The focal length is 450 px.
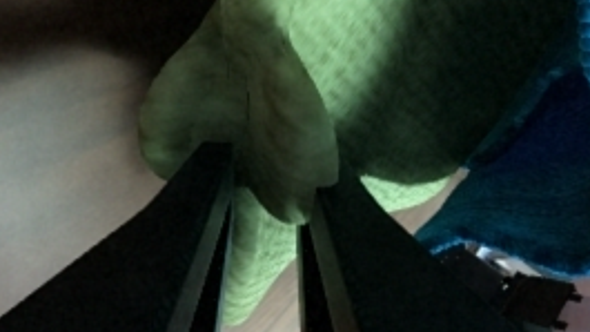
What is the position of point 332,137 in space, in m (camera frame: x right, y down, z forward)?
(0.005, -0.005, 0.070)

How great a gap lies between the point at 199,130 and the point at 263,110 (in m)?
0.017

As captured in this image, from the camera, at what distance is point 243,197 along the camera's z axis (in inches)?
3.79

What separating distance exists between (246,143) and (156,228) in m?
0.031

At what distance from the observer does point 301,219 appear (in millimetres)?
78

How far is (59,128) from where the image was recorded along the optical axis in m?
0.102

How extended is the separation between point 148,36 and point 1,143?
4.0 centimetres

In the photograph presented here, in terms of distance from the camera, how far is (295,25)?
0.078m

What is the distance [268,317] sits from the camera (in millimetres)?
292

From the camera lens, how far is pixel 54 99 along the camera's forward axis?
96mm

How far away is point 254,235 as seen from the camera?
102 mm

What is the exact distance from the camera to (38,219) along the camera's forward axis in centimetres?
11.4

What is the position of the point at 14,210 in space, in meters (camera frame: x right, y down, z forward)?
(-0.068, 0.010, 0.106)

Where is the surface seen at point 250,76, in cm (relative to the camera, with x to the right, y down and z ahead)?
(-0.8, -1.6, 7.7)

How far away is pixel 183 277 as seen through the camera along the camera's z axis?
0.051 metres
